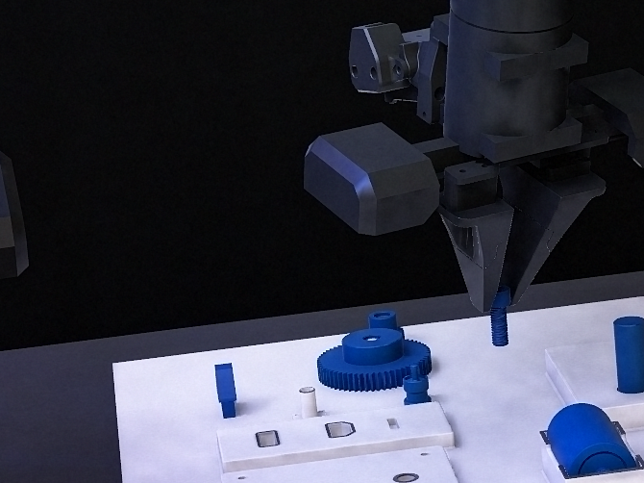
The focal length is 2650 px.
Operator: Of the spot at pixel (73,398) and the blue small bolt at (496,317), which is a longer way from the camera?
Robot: Farther: the spot at pixel (73,398)
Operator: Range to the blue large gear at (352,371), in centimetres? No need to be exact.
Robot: 143 cm from the camera.
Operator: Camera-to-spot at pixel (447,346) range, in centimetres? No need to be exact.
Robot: It's 148 cm away.
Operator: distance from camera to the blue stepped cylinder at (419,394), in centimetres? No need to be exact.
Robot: Maybe 139 cm.
